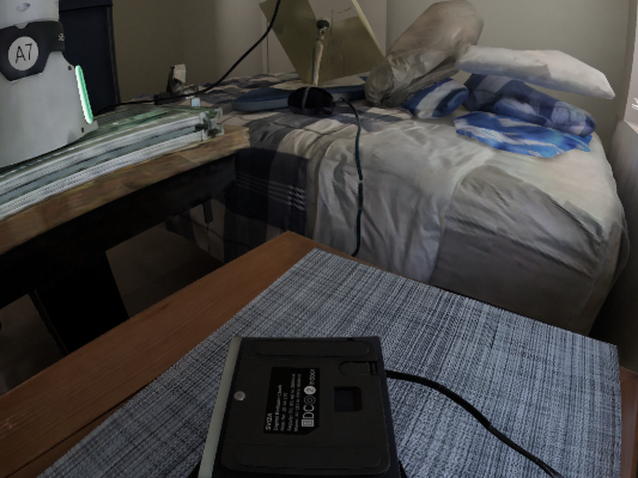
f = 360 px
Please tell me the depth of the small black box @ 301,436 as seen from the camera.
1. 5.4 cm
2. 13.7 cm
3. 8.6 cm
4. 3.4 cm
2.
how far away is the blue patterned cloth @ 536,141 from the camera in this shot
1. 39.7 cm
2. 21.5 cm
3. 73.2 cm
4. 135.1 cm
3.
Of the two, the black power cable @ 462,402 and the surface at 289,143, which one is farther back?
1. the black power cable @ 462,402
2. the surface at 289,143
2.
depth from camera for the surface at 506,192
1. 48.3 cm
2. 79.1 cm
1.
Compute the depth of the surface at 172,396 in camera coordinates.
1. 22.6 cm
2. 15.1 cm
1.
